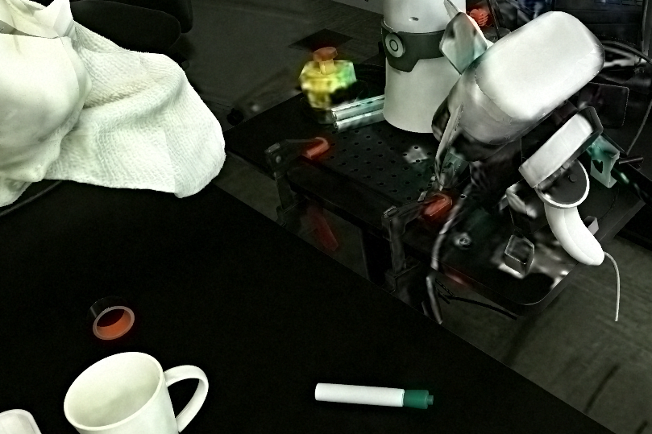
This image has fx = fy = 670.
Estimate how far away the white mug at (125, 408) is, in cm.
59.6
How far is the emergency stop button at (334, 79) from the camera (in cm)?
108.9
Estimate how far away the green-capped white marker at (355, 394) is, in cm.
70.0
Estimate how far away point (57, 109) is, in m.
0.451
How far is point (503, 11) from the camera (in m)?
1.382
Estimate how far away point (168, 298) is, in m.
0.827
